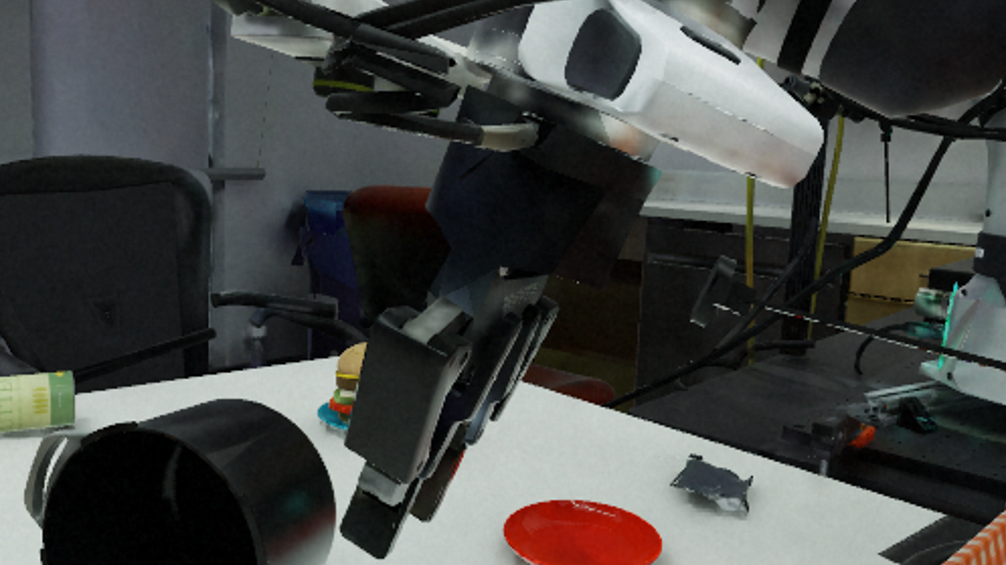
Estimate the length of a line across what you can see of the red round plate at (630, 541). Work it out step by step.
True size ≈ 9.2 cm
Opposite edges: (506, 539), (661, 539)
Size in the image = 661 − 506 = 155 px
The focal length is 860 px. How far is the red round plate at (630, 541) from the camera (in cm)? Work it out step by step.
Distance from the camera = focal length × true size / size in the image = 860 × 9.2 / 155 = 51.0 cm
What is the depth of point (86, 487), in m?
0.403
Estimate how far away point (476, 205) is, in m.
0.287
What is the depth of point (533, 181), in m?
0.283
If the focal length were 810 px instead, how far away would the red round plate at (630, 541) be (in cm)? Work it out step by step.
Distance from the camera = focal length × true size / size in the image = 810 × 9.2 / 155 = 48.1 cm
